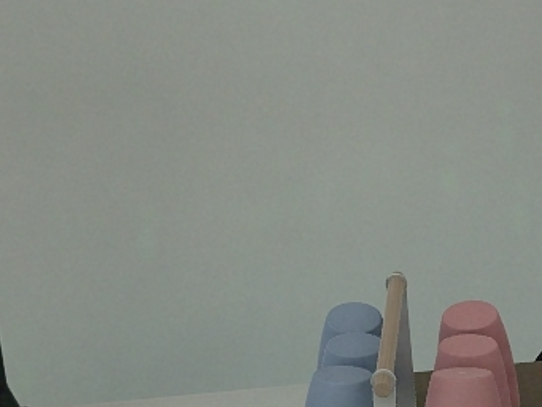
distance from camera to the spot at pixel column 499, row 391, in meters? Digits only.
Answer:
1.48
Estimate the distance between the camera and the white cup rack at column 391, row 387. I need it in meters. Digits only.
Answer:
1.39
Could you estimate how far the spot at pixel column 390, row 328 is from the camera, in meters? Digits only.
Answer:
1.47
